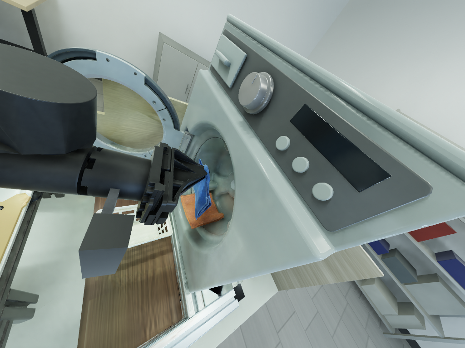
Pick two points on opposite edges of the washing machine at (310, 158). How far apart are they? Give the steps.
Real span ≈ 22.1 cm
Edge pixels: (281, 43), (334, 252)
Apparent span = √((334 - 281)² + (252 - 43)²) = 216 px
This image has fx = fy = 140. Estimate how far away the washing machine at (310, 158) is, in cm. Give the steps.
Distance from the camera = focal length · real span / apparent span = 140 · 22.1 / 216 = 14.3 cm
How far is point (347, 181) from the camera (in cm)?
10.9
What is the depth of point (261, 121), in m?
0.18
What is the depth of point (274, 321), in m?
1.18
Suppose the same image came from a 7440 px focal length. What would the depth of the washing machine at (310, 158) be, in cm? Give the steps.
Distance from the camera = focal length · real span / apparent span = 7440 · 22.1 / 216 = 761.2 cm
